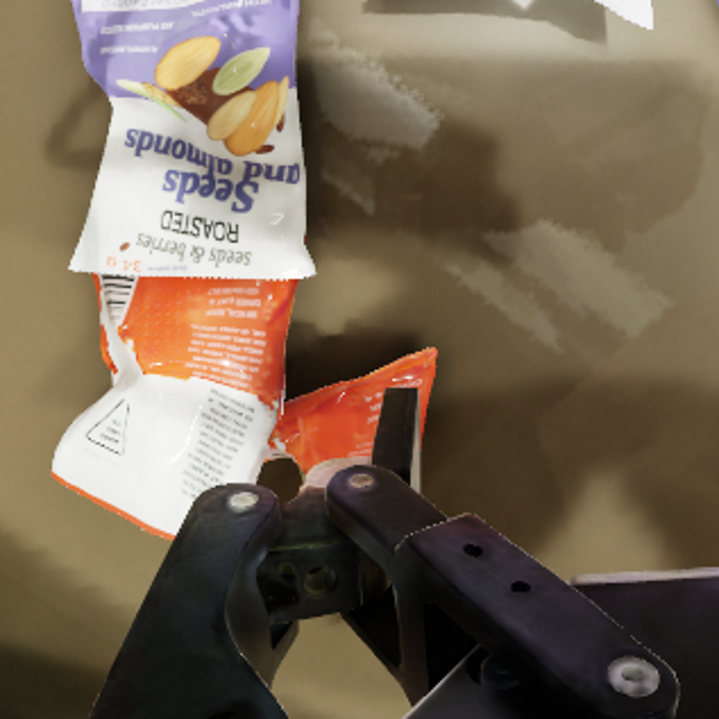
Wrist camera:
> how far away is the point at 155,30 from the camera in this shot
The depth is 19.1 centimetres.
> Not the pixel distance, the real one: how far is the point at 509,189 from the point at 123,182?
Straight line: 11.8 centimetres.
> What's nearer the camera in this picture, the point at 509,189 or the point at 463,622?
The point at 463,622 sits closer.
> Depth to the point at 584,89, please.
Somewhere near 20.6 centimetres.
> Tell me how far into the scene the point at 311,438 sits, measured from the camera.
Approximately 22.8 centimetres.
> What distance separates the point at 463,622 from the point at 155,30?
I'd say 17.8 centimetres.
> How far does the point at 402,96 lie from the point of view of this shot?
Depth: 21.4 centimetres.
